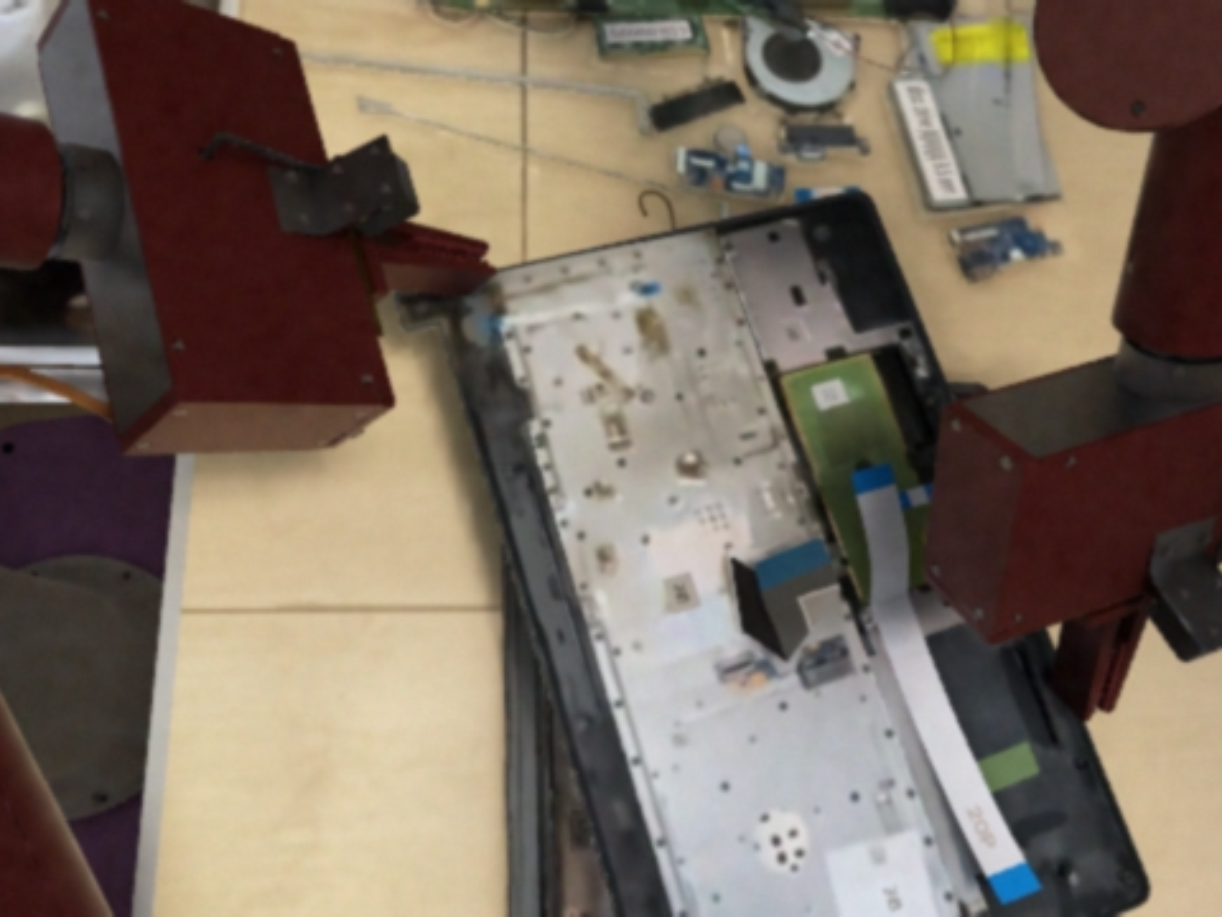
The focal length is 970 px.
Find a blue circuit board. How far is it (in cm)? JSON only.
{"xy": [739, 164], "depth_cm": 56.4}
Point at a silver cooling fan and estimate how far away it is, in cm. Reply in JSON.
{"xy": [828, 85], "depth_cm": 58.3}
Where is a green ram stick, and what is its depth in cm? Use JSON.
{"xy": [663, 42], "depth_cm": 58.0}
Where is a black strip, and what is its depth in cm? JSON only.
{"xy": [673, 108], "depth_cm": 56.9}
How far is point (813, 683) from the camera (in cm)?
43.7
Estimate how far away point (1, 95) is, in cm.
66.4
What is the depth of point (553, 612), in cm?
43.1
